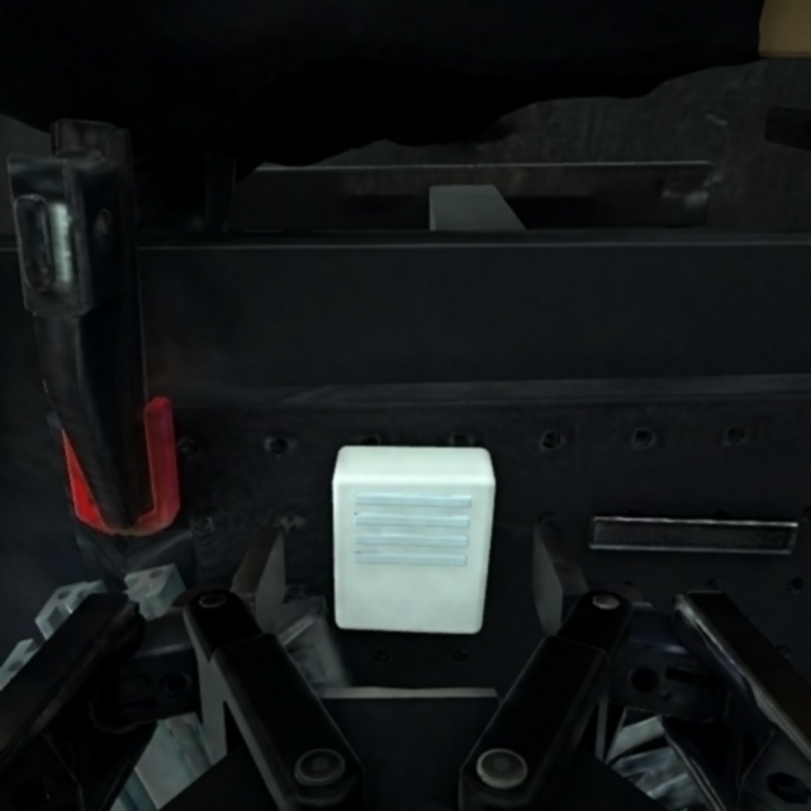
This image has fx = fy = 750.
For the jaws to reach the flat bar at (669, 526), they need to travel 0.075 m right, 0.003 m up and 0.008 m forward.
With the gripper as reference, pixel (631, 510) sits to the right.
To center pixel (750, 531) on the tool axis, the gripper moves 0.098 m right and 0.001 m up.
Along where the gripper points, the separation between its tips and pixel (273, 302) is 0.019 m.
